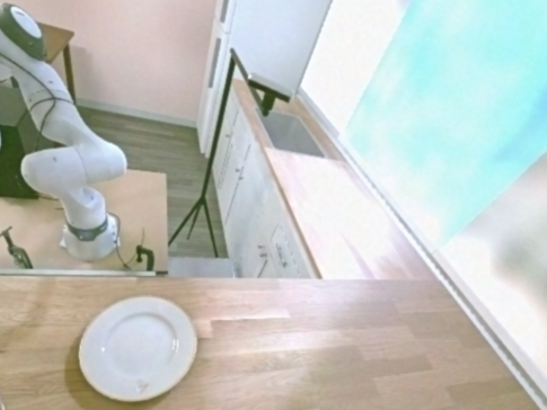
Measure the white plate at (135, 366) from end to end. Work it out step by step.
Physical span ≈ 25.5 cm
Edges: (80, 348), (195, 348)
Span in pixels = 195 - 80 = 115 px
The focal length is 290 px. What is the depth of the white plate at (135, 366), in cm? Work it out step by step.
Depth = focal length · physical span / span in pixels = 290 · 25.5 / 115 = 64.3 cm
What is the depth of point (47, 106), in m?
0.746
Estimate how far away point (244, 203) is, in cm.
190.0
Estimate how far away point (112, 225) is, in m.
1.105
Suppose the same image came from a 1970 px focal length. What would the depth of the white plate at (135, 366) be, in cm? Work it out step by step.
Depth = focal length · physical span / span in pixels = 1970 · 25.5 / 115 = 436.8 cm
